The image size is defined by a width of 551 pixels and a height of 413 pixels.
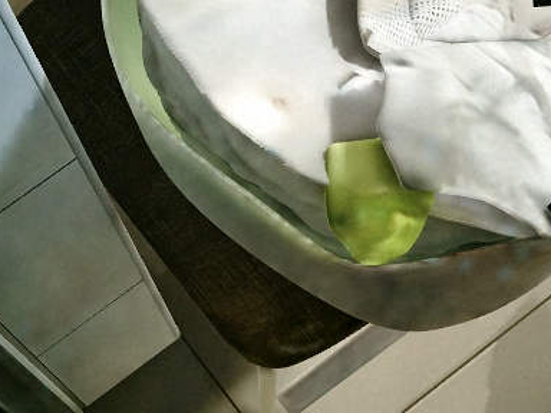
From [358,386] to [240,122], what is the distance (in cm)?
76.0

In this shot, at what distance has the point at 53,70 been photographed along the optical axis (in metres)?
1.110

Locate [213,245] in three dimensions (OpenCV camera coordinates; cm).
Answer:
(-5.1, 3.2, 104.5)

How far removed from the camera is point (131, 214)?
1.078 metres

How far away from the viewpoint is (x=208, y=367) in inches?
57.78

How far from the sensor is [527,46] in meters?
0.760

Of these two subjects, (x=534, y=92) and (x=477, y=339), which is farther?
(x=477, y=339)

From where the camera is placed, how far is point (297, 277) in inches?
35.28

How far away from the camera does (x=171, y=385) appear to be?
4.800 ft

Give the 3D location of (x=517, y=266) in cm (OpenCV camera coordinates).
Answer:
(15.4, 3.8, 81.3)

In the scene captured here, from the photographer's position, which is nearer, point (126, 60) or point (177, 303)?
point (126, 60)

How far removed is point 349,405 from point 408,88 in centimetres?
78.6

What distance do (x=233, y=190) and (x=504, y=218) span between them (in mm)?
170

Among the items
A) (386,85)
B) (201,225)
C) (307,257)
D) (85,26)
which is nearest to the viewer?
(386,85)

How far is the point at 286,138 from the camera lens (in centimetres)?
74.4

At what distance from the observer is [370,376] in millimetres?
1453

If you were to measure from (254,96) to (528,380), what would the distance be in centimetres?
79.6
